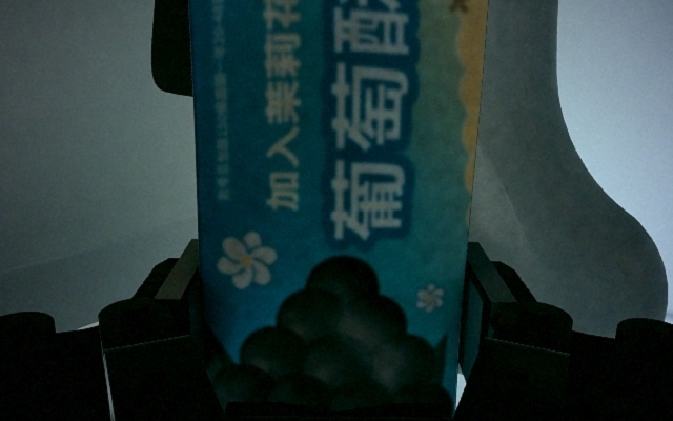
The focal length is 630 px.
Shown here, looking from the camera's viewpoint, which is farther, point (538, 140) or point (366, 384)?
point (538, 140)

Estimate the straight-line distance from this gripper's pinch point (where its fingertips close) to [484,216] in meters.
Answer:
0.182

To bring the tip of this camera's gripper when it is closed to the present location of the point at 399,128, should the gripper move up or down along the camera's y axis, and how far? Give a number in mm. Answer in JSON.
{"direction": "up", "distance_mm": 33}

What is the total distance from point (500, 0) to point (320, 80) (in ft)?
0.678

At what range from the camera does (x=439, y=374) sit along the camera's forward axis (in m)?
0.133

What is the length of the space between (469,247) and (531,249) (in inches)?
7.06

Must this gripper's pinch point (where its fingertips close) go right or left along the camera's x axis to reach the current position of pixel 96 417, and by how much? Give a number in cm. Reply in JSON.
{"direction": "left", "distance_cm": 4.1}

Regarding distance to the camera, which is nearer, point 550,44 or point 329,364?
point 329,364

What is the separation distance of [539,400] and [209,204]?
70 millimetres

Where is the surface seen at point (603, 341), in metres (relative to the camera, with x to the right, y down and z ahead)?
(0.048, 0.023, 0.113)

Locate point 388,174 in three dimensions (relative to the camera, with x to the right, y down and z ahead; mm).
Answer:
(10, -7, 119)

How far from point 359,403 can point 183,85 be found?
197.3 cm

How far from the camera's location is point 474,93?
0.117 meters

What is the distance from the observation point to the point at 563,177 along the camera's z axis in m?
0.318

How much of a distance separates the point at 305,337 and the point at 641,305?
0.822ft

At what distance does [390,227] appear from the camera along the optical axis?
12.2cm

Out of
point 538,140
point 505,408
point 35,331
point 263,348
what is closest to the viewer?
point 505,408

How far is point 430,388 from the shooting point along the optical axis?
0.134 metres

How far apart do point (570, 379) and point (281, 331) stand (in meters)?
0.055

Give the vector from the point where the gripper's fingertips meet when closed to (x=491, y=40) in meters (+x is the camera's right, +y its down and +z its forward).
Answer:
(0.073, -0.097, 0.140)

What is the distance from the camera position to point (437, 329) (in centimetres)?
13.0

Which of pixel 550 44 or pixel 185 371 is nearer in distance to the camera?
pixel 185 371

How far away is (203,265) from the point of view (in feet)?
0.411

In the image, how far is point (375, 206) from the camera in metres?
0.121

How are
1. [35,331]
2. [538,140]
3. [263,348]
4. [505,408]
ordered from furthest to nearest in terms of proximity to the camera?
[538,140] > [263,348] > [35,331] > [505,408]

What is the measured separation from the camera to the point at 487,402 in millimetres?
77

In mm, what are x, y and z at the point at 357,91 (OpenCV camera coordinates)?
(4, -22, 114)
